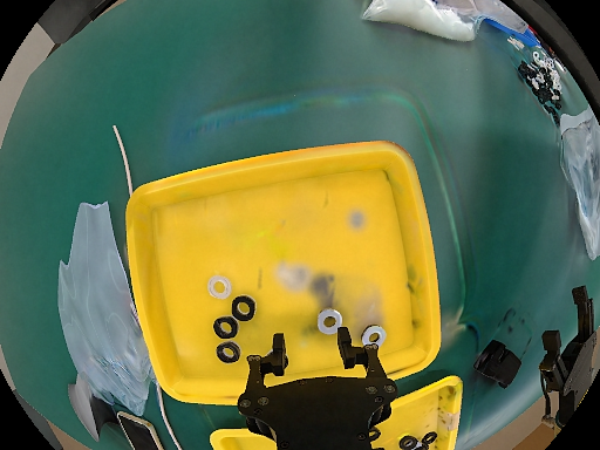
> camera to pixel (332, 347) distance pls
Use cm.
22.6 cm
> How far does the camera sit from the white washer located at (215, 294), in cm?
22.7 cm
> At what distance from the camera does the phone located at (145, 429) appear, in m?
0.194 m
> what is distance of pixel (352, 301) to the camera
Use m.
0.232 m
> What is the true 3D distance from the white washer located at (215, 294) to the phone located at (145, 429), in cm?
28.6 cm
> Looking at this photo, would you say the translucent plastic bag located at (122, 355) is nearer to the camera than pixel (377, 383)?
No
